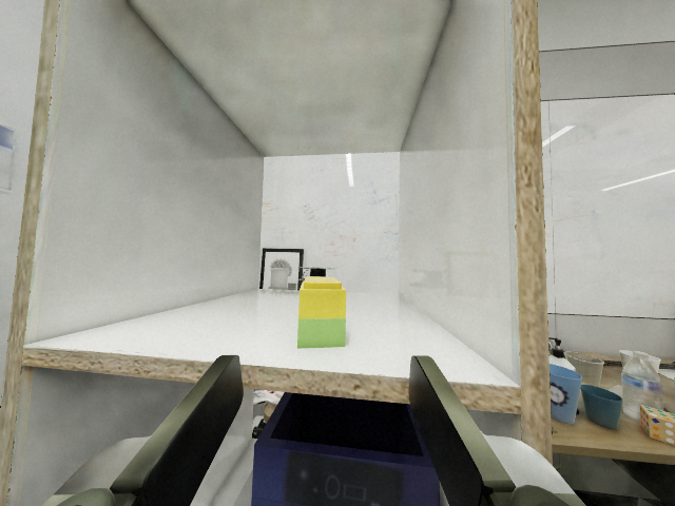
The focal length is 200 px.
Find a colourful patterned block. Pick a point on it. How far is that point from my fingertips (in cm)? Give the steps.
Where the fingertips would meet: pixel (327, 364), depth ≈ 8.4 cm
Colourful patterned block: pixel (664, 425), depth ≈ 50.8 cm
Forward = object depth - fingertip depth = 50.8 - 8.4 = 42.4 cm
Right of the fingertips ≈ 84.0 cm
Down from the fingertips ≈ 39.3 cm
Total distance = sqrt(forward^2 + right^2 + down^2) = sqrt(42.4^2 + 84.0^2 + 39.3^2) = 102.0 cm
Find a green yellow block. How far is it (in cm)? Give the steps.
Position in the image: (306, 334)
Edge pixels: (297, 333), (345, 333)
Size in pixels = 345 - 297 = 48 px
Real size ≈ 3.2 cm
Distance from the camera = focal length * real size / size in pixels = 200 * 3.2 / 48 = 13.3 cm
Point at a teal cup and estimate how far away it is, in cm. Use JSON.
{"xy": [609, 405], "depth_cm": 54.3}
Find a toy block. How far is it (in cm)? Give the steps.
Position in the image: (323, 298)
Edge pixels: (299, 297), (345, 297)
Size in pixels = 345 - 299 = 46 px
Real size ≈ 3.1 cm
Distance from the camera = focal length * real size / size in pixels = 200 * 3.1 / 46 = 13.5 cm
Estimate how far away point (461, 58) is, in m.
0.15
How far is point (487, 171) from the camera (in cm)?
12.0
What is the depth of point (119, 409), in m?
0.18
